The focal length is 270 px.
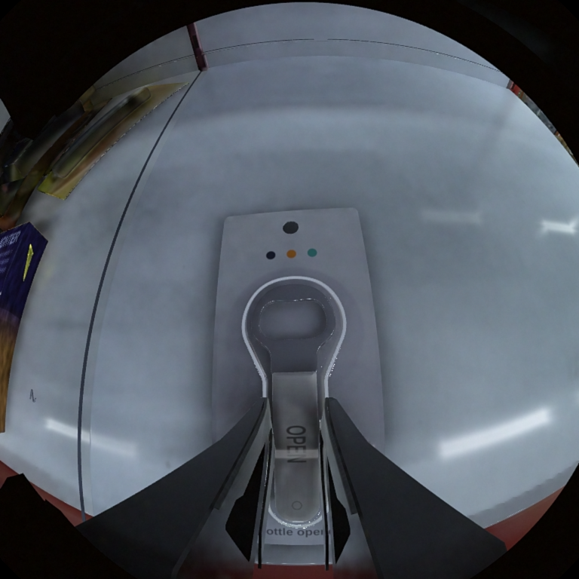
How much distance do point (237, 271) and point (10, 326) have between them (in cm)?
19.2

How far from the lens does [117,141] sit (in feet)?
0.711

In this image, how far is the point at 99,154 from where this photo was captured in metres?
0.210

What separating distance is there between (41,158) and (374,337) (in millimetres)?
406

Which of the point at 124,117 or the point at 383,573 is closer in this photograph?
the point at 383,573

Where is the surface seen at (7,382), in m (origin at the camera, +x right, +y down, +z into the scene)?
(-0.214, 0.071, 0.118)

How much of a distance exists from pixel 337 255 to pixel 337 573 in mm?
127

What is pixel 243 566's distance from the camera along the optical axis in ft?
0.150

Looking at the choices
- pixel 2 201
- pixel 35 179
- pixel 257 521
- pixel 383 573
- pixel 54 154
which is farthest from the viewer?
pixel 54 154

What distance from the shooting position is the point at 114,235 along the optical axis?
0.161 m

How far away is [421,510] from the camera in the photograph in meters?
0.032

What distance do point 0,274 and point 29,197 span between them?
0.150 meters

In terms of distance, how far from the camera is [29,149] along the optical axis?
0.466 ft

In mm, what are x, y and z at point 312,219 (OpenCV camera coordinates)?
(12, -36, 137)

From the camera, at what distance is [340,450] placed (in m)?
0.058

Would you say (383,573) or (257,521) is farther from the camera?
(257,521)

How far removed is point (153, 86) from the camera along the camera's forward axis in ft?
0.904
